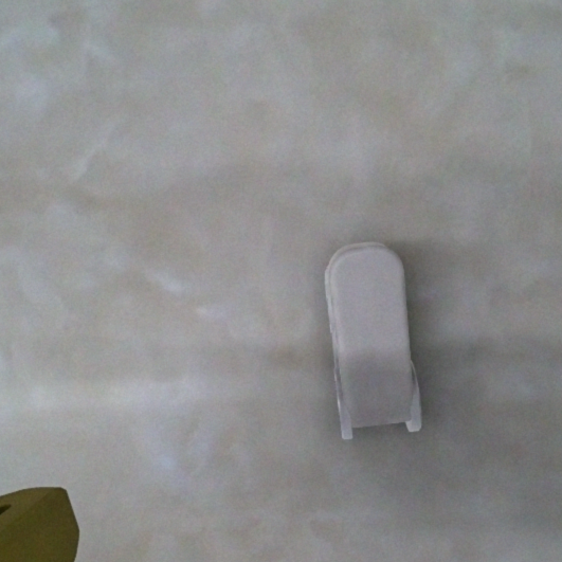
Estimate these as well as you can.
Can you estimate how long the small light grey block is? 61 mm
